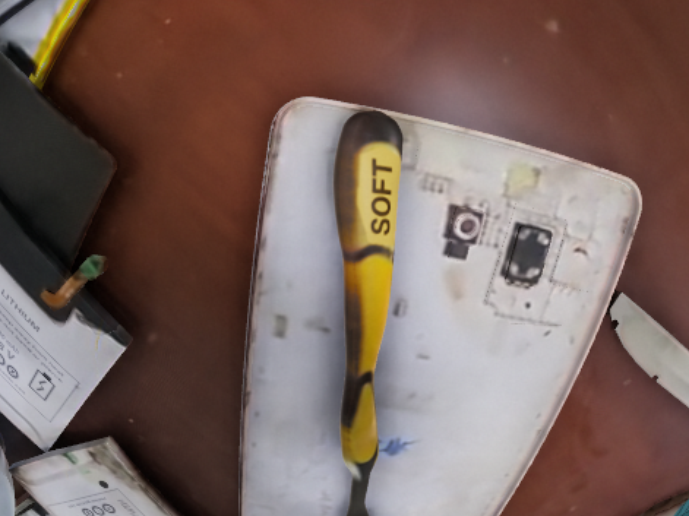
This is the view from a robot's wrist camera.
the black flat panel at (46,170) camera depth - 4 in
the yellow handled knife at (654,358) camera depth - 5 in
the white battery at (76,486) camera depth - 6 in
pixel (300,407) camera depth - 5 in
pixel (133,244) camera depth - 5 in
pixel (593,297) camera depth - 5 in
